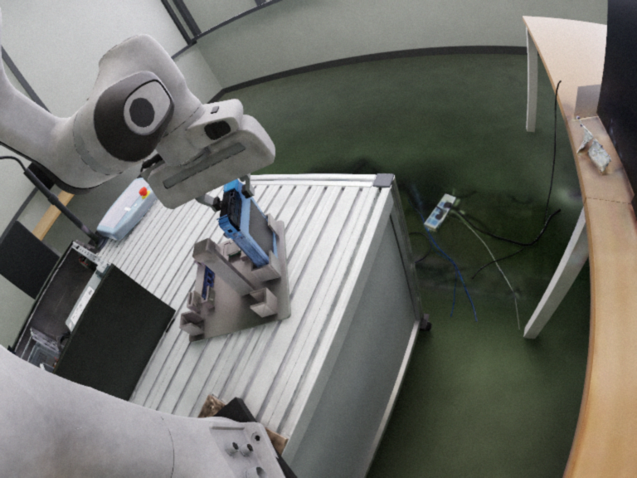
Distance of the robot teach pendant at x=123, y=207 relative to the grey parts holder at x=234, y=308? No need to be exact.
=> about 0.70 metres
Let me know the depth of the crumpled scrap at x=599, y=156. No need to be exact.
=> about 0.44 metres
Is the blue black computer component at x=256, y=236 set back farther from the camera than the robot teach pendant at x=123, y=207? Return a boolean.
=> false
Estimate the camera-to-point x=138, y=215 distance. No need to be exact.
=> about 0.87 metres
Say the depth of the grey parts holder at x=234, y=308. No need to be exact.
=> about 0.52 metres
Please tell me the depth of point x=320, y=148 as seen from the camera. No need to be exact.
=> about 2.20 metres
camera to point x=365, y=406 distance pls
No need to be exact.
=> about 0.67 metres
